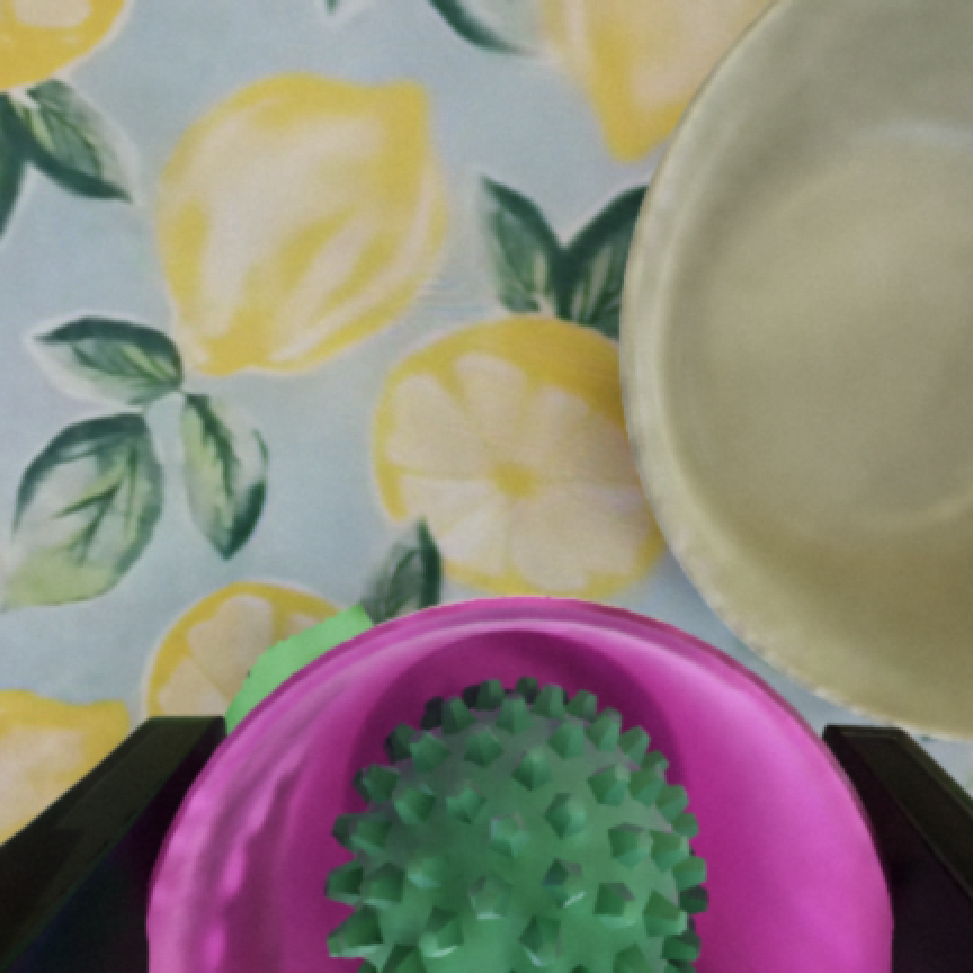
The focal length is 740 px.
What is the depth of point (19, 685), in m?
0.198
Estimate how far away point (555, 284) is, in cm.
18.7
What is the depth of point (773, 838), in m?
0.071
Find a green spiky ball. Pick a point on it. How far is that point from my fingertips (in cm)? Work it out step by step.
Where the fingertips would meet: pixel (523, 796), depth ≈ 7.6 cm
Green spiky ball: pixel (559, 857), depth ≈ 6.0 cm
Ahead = object depth - fingertip depth = 6.0 - 7.6 = -1.6 cm
Right of the fingertips ≈ 0.3 cm
Down from the fingertips ≈ -0.2 cm
Total distance = sqrt(ahead^2 + right^2 + down^2) = sqrt((-1.6)^2 + 0.3^2 + (-0.2)^2) = 1.6 cm
